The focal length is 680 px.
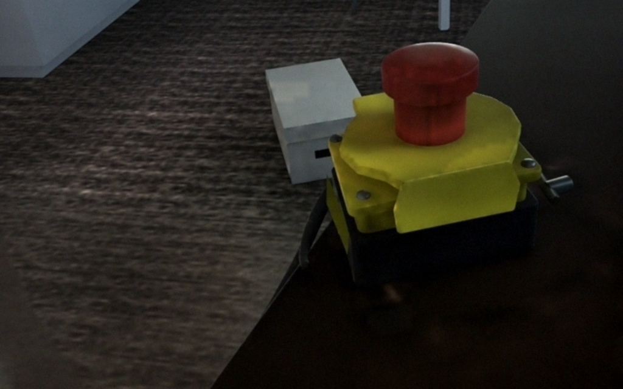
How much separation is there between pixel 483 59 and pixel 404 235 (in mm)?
236

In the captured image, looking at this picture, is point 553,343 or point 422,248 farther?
point 422,248

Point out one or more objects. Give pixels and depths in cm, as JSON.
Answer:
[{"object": "stop button", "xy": [468, 169], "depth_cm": 26.4}]

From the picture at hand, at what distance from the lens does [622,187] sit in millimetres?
337

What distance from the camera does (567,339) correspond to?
26.1cm

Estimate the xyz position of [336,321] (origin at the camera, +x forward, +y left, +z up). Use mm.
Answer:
(281, -10, -53)

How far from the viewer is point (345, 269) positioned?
308 mm

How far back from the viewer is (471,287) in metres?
0.290

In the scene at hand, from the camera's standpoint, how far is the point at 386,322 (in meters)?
0.278

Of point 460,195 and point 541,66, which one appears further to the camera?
point 541,66

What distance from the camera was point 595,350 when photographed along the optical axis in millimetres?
255

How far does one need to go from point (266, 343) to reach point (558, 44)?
33.0cm

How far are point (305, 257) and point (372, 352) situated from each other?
2.49 inches

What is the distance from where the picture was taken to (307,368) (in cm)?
26.2

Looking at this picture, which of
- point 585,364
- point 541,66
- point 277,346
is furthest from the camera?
point 541,66

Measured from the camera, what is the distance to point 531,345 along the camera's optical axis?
0.260 metres

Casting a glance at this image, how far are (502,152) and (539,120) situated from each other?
0.142 meters

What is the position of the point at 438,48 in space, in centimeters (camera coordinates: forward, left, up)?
(27.6, -5.1, 5.9)
